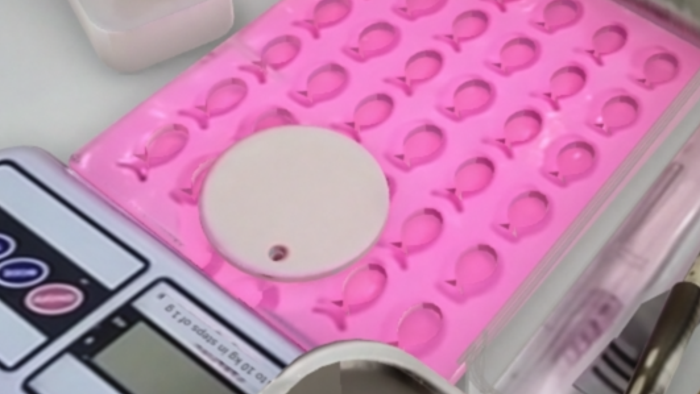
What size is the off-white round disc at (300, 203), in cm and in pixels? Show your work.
Physical span ≈ 6.4 cm
Endpoints: (198, 203), (388, 203)
Apparent span = 388 - 198 = 190 px
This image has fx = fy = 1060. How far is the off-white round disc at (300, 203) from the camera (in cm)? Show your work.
Depth = focal length × physical span / apparent span = 1060 × 6.4 / 190 = 35.7 cm
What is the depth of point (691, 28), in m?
0.42
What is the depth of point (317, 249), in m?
0.35
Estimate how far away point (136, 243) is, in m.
0.35
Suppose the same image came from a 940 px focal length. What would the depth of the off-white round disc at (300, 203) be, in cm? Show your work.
Depth = focal length × physical span / apparent span = 940 × 6.4 / 190 = 31.7 cm
